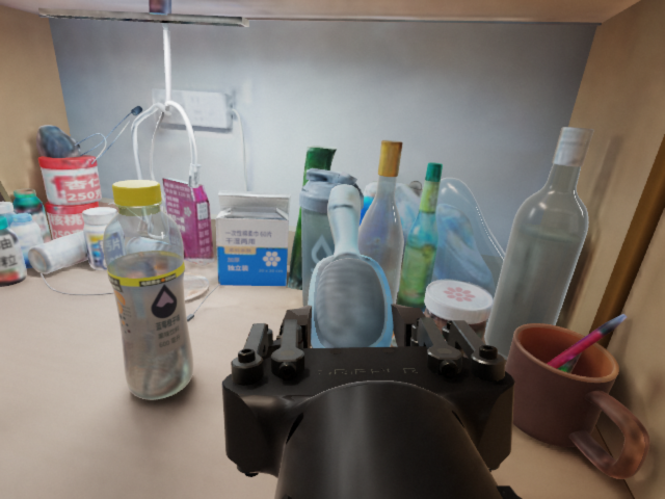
What's the distance to the brown mug at (540,386) from the camera position? Tell me briefly.
Estimated at 0.358 m.
What is the direct line distance between the clear bottle at (162,321) and the light blue hairbrush at (350,321)? Answer in a sentence.
That's roughly 0.246 m.
The light blue hairbrush at (350,321) and the spot at (434,406): which of them is farther from the lens? Answer in a sentence.
The light blue hairbrush at (350,321) lies farther out.
Tell me the distance between the camera and the spot at (253,432). Answer in a sentence.
It's 0.103 m away.
Is it more than 0.2 m from the camera to the spot at (315,366)?
no
Along the viewing direction, how far away is the clear bottle at (162,321)? Answer in a sentence.
The camera is 0.363 m from the clear bottle at (162,321).
Determine whether the spot at (529,428) or the spot at (309,310) is closer to the camera. Answer in a sentence.
The nearer one is the spot at (309,310).
How much distance separates the camera from the spot at (314,466)? Tell me briefly.
Roughly 0.066 m from the viewpoint.
